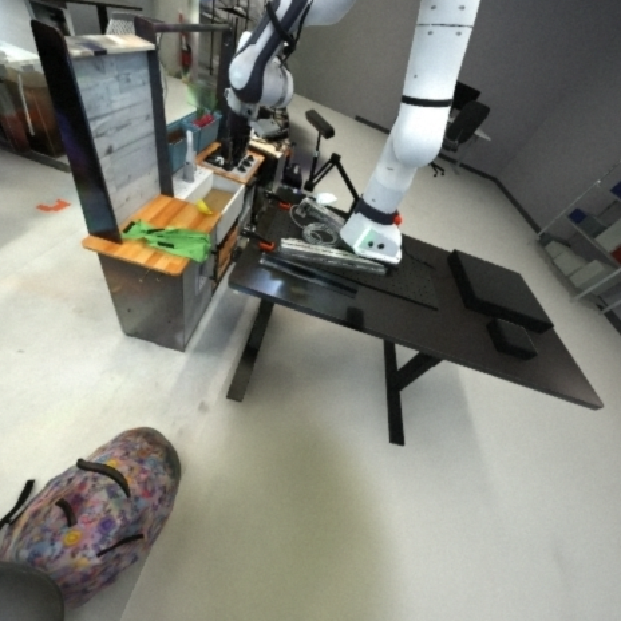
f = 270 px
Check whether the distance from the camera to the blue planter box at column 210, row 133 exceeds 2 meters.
no
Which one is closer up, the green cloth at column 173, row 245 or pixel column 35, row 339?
the green cloth at column 173, row 245
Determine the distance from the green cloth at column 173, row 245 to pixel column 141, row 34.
0.58 meters
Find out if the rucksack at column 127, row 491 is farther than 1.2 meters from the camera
no
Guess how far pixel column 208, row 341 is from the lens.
1.36 meters
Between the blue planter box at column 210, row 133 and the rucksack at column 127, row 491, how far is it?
1.49 meters
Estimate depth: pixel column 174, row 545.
0.90 meters
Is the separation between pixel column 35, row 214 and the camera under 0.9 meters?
no
